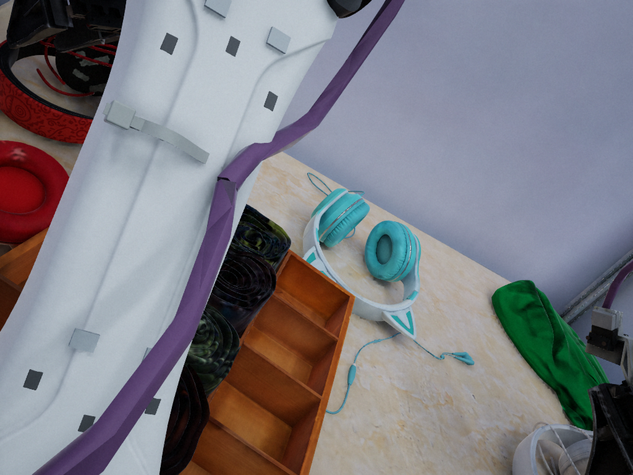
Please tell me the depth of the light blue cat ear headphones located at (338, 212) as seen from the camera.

72.8cm

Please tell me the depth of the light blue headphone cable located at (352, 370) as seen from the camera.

59.0cm

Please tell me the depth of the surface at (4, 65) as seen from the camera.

56.5cm

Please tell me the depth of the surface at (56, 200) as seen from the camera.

44.5cm

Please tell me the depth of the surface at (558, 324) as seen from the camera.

93.2cm

